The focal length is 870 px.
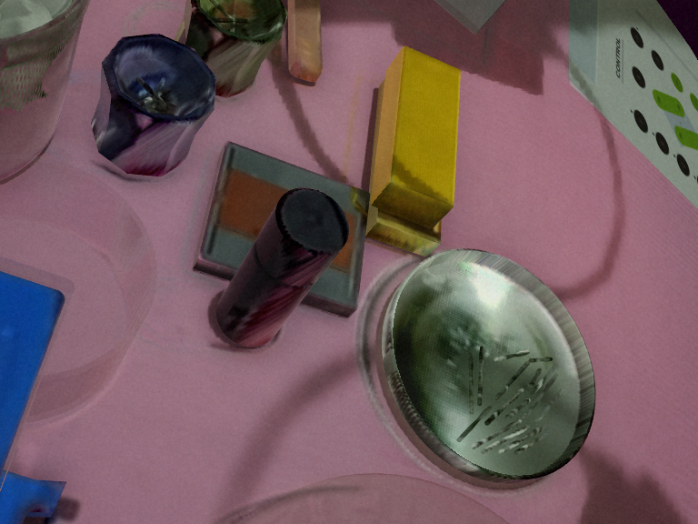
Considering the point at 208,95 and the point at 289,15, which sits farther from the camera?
the point at 289,15

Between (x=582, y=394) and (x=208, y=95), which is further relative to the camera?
(x=582, y=394)

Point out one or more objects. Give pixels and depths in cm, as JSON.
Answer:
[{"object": "yellow box", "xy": [426, 115], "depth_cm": 28.1}, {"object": "small black bottle", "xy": [247, 313], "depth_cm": 22.6}, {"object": "tan rectangular block", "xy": [305, 58], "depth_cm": 29.4}]

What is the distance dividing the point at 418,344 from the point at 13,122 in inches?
5.08

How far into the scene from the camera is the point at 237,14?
277mm

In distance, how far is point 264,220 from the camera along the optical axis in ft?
0.837

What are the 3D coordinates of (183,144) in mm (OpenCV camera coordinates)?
(-47, -34, 249)

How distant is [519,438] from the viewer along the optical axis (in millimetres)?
262

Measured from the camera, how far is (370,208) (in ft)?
0.918

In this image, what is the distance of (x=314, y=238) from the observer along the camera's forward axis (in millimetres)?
201

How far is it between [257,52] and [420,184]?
0.064 m

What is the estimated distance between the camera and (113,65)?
23.4 centimetres

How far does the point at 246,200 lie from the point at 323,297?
3.6 centimetres

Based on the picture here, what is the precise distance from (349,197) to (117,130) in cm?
7.4

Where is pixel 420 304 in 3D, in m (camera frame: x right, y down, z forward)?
(0.022, 0.013, 0.271)

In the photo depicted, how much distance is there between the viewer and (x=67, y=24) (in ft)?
0.648

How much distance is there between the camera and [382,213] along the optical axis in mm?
273

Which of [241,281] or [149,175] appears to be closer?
[241,281]
